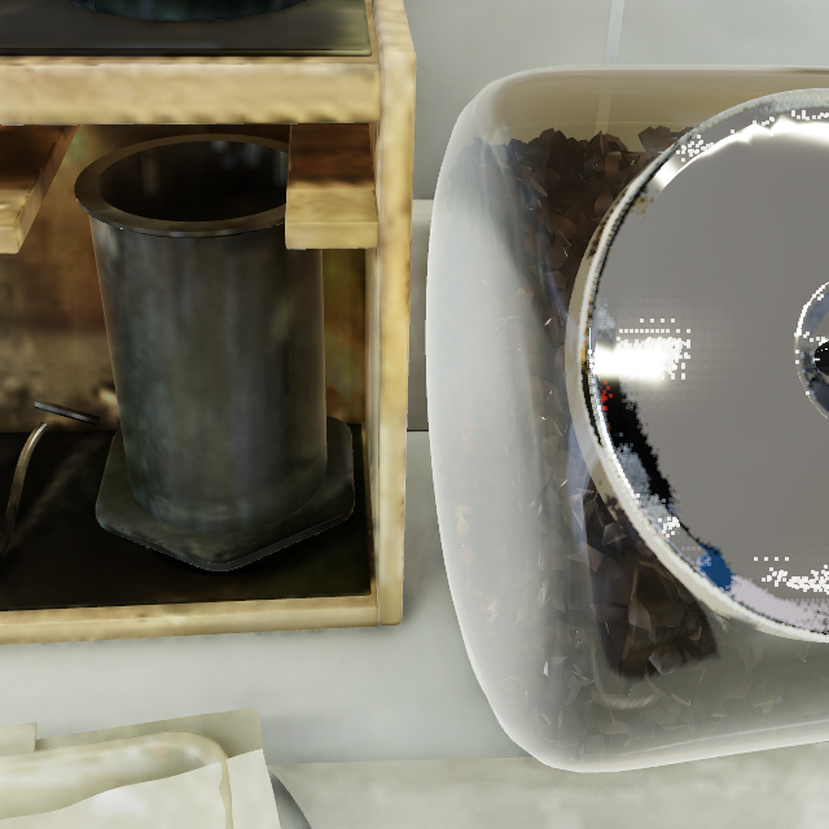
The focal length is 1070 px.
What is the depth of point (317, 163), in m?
0.313
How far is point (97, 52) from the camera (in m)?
0.257
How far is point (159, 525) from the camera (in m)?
0.366
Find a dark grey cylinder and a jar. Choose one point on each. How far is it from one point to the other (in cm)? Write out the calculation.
Dark grey cylinder: at (213, 482), depth ≈ 35.1 cm
Jar: at (610, 626), depth ≈ 24.3 cm
Gap across the image ≈ 11.4 cm
Depth gap = 35.1 − 24.3 = 10.8 cm
Straight-line distance = √(gap across the image² + depth gap²) = √(11.4² + 10.8²) = 15.7 cm
